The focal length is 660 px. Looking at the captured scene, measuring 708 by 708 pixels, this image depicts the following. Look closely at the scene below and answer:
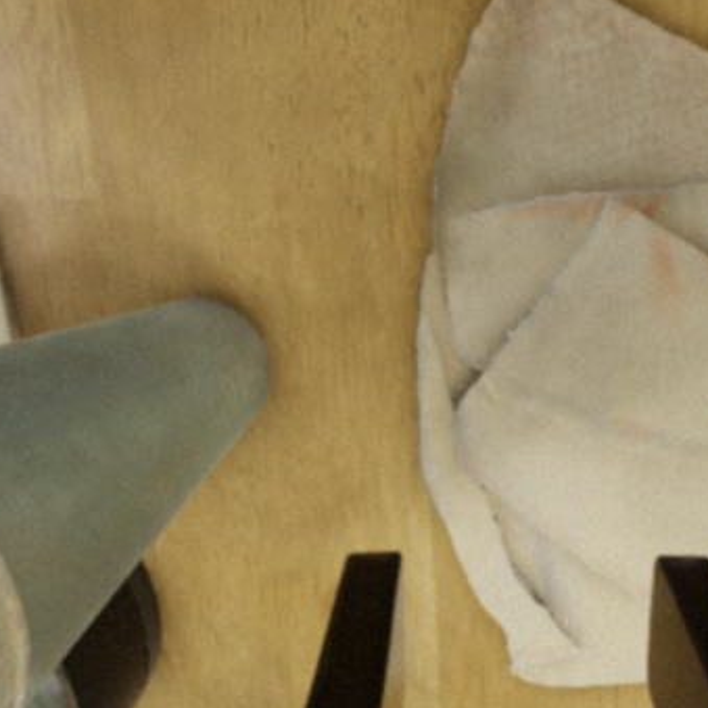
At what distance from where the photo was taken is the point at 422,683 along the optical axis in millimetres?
297

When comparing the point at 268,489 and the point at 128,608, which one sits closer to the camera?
the point at 268,489

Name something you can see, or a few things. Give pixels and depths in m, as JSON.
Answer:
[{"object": "green cup", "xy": [88, 429], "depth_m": 0.180}, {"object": "white towel", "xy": [617, 297], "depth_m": 0.195}]

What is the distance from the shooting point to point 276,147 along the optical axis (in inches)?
9.25

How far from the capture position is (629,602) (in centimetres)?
24.2

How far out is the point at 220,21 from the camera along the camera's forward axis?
0.742ft

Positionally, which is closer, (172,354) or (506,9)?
(506,9)

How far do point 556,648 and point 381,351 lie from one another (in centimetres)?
13.1

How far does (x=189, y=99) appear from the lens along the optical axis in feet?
0.79

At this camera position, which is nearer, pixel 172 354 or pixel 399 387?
pixel 172 354

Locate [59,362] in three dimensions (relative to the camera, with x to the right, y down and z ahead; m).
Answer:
(-0.075, 0.000, 0.191)

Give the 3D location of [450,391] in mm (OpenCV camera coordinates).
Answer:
(36, 13, 242)

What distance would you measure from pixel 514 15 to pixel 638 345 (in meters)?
0.11

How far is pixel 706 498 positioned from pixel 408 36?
18.4 cm

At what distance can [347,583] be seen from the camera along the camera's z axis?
8.5 cm

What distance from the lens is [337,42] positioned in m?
0.21

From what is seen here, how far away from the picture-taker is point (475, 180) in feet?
0.68

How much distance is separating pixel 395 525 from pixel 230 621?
0.10 m
